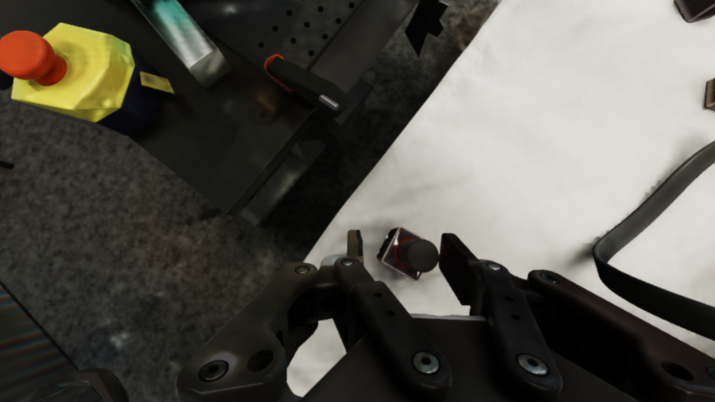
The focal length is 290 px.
Q: I want to know how far the emergency stop button located at [72, 72] is from the camera. Roughly is fine.
A: From the lens, the emergency stop button located at [72, 72] is about 10 inches away.
Q: What's the camera depth reading for the spot at pixel [431, 74]? Roughly is fine.
A: From the viewpoint of this photo, the spot at pixel [431, 74] is 45 inches away.
Q: When you look at this picture and think about how far things are from the camera, which would you say is nearer, the black strap located at [669, 301] or the spot at pixel [254, 246]?
A: Comparing how far the black strap located at [669, 301] and the spot at pixel [254, 246] are from the camera, the nearer is the black strap located at [669, 301].
Q: By how much does the camera's distance to the spot at pixel [174, 332] exceed its distance to the spot at pixel [321, 244]? Roughly is fine.
A: Seen from the camera, the spot at pixel [174, 332] lies further off than the spot at pixel [321, 244] by about 29 inches.
Q: Okay, how far behind the spot at pixel [259, 387] does the spot at pixel [158, 218] sit? Roughly is fine.
A: The offset in depth of the spot at pixel [158, 218] relative to the spot at pixel [259, 387] is 37 inches.
